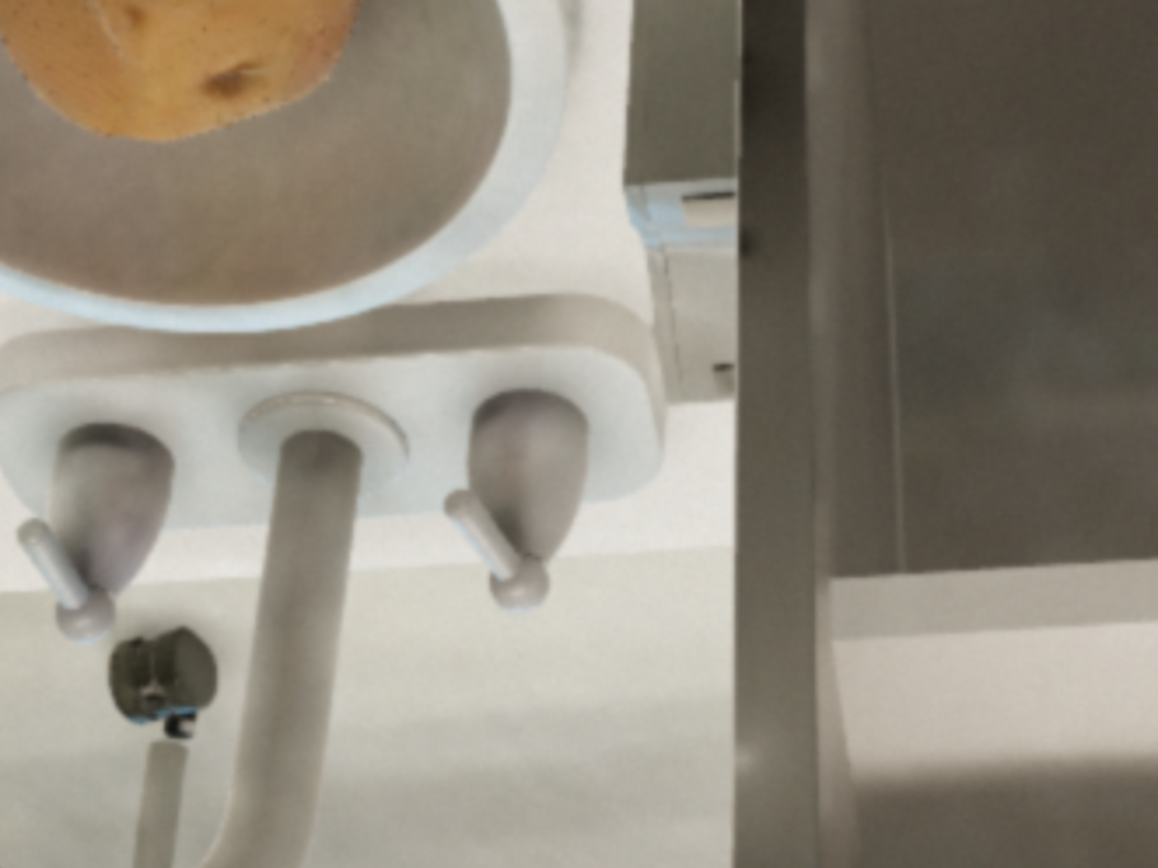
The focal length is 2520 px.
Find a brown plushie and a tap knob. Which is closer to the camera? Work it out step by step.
Brown plushie: pixel (162, 26), depth ≈ 47.6 cm
Tap knob: pixel (523, 470), depth ≈ 55.8 cm
Compare the depths: 47.6 < 55.8
Answer: brown plushie
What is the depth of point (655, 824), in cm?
163.7
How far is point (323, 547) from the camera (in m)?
0.560
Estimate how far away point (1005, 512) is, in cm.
61.8
